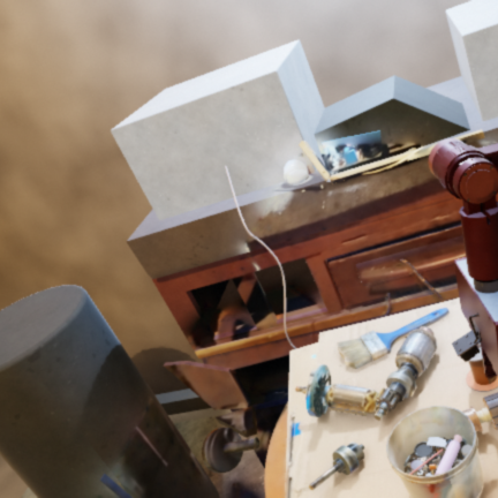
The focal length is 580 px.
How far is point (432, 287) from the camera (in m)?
1.217
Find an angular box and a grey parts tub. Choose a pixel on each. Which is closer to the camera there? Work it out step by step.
Angular box: pixel (355, 120), depth ≈ 107.7 cm
Grey parts tub: pixel (447, 483), depth ≈ 67.8 cm
Comparison: 67.8 < 107.7
Answer: grey parts tub
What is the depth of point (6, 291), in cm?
211.9
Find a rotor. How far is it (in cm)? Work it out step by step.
Position in the image: (322, 400)
Edge pixels: (307, 384), (366, 415)
Apparent span = √((366 − 307)² + (415 − 384)²) = 67 px
Real span ≈ 10.2 cm
Depth = focal length × real span ÷ apparent span = 580 × 10.2 ÷ 67 = 88.3 cm
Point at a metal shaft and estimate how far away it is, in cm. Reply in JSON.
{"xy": [342, 462], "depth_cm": 81.3}
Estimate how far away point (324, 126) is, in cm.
111.5
